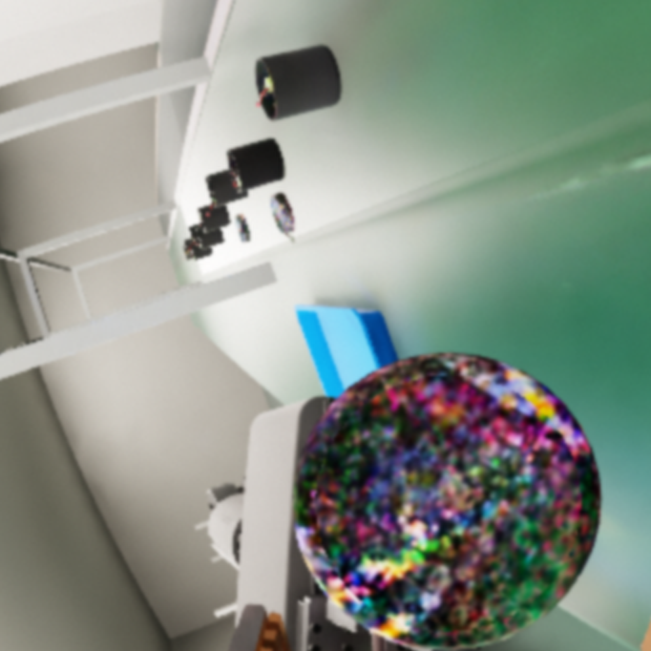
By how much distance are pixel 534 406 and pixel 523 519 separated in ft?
0.091

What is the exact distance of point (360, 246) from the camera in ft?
2.688

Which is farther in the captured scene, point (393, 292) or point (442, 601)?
point (393, 292)

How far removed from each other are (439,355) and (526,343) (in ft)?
1.283

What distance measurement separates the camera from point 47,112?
128.0 centimetres

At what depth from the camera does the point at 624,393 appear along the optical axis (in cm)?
41.0

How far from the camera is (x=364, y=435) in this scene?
14.7 centimetres

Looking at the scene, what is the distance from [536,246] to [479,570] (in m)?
0.353

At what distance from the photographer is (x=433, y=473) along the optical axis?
143 mm

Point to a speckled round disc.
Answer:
(400, 528)

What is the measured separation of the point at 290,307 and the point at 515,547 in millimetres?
1281

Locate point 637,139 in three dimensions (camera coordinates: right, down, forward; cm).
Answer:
(17.5, -10.2, 30.8)

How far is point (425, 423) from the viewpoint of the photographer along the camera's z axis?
14.6cm

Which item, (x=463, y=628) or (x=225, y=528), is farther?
(x=225, y=528)

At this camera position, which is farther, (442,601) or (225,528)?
(225,528)

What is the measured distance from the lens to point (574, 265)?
0.411m

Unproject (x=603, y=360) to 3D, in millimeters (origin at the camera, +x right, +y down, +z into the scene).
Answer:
(199, 30, 419)

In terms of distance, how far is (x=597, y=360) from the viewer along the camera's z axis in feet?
1.399
